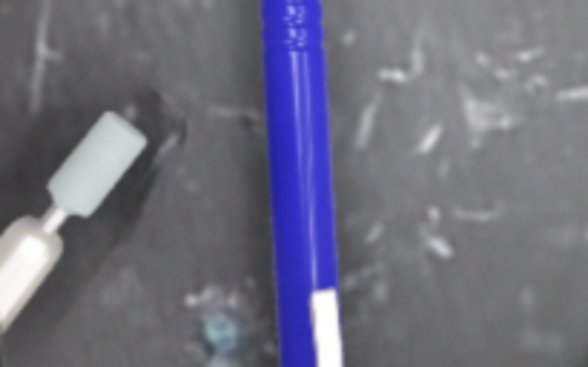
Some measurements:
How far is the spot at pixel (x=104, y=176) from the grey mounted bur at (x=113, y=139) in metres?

0.005m

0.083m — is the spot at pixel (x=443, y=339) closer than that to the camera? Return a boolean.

false

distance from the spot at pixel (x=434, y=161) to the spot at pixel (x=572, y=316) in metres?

0.027m

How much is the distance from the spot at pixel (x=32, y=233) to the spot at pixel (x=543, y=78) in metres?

0.066m

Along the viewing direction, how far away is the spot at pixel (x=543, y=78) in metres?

0.144m

